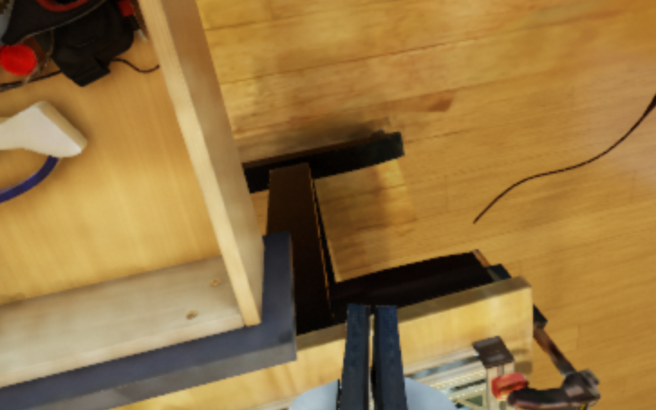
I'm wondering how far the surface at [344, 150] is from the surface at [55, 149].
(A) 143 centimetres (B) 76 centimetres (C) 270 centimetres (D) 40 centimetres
B
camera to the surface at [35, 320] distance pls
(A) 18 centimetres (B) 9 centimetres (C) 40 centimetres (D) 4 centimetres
C
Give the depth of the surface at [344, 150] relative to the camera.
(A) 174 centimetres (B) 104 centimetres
B
